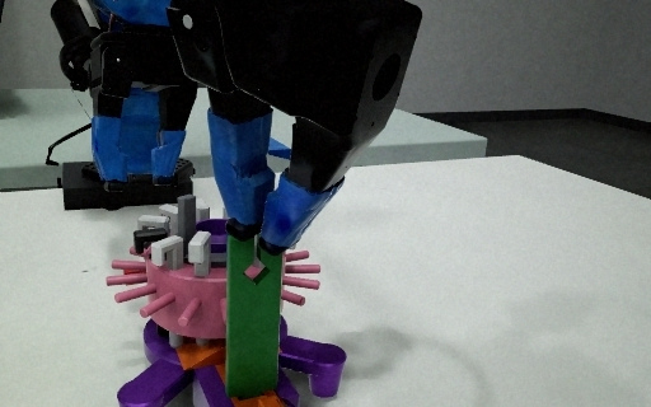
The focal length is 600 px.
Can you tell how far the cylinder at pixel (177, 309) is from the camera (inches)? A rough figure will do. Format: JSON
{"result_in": 12}
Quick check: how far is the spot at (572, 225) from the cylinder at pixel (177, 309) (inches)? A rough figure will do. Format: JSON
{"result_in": 18}
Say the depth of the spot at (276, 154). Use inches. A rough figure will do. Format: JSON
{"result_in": 34}
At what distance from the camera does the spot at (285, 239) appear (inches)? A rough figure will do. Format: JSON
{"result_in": 9}
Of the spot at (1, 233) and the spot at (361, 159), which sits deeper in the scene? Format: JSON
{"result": "spot at (361, 159)"}
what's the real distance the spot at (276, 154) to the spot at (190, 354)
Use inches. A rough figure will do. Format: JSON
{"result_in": 23}
